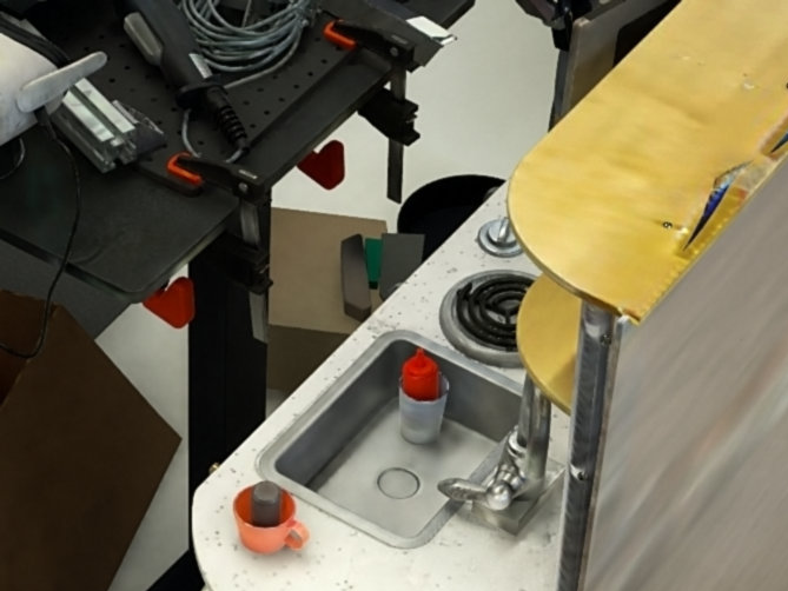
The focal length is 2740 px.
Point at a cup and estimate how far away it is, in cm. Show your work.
Location: (424, 422)
Endpoints: (399, 409), (444, 409)
Size in the image = 444 - 399 = 45 px
Real size ≈ 4.3 cm
Depth = focal length * real size / size in the image = 2740 * 4.3 / 45 = 261.8 cm
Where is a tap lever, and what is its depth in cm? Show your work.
Location: (494, 497)
Endpoints: (438, 490), (521, 490)
Size in the image = 521 - 438 = 83 px
Real size ≈ 7.9 cm
Depth = focal length * real size / size in the image = 2740 * 7.9 / 83 = 260.8 cm
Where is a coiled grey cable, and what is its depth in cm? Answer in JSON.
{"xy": [237, 54], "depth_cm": 271.3}
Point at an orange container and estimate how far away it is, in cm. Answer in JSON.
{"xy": [275, 536], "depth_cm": 247.1}
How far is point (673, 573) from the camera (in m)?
2.612
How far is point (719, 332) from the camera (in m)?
2.377
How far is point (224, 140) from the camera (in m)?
2.651
